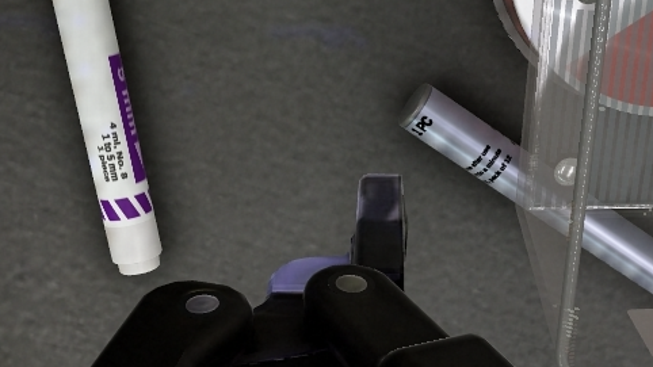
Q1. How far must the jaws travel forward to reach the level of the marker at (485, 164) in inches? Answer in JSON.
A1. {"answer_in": 3.9}

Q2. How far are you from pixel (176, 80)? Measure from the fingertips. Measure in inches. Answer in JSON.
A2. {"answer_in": 5.6}

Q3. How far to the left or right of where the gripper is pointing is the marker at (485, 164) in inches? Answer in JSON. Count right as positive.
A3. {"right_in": -0.3}

